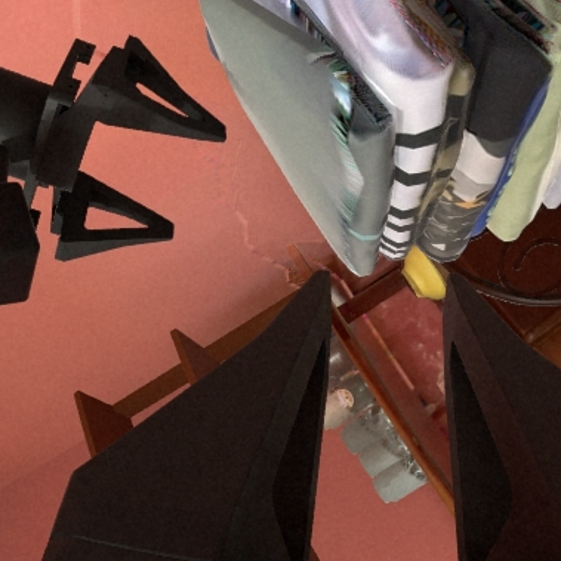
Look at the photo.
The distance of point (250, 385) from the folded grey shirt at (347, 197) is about 20.0cm.
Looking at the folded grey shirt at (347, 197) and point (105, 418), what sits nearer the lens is the folded grey shirt at (347, 197).
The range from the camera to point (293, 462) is 10.2cm.
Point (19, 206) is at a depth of 22.7cm.
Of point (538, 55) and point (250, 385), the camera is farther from point (538, 55).
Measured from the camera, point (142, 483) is 5.4cm away.
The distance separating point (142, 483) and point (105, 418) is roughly 162.9cm.
